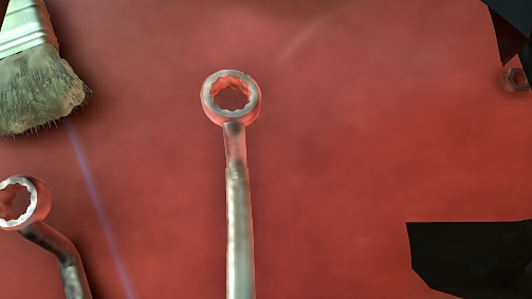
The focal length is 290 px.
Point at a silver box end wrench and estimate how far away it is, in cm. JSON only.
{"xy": [237, 209], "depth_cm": 9.3}
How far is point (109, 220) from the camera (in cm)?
12.4
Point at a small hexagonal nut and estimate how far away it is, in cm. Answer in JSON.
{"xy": [514, 89], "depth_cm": 12.2}
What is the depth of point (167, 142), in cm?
12.8
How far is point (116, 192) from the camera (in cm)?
12.6
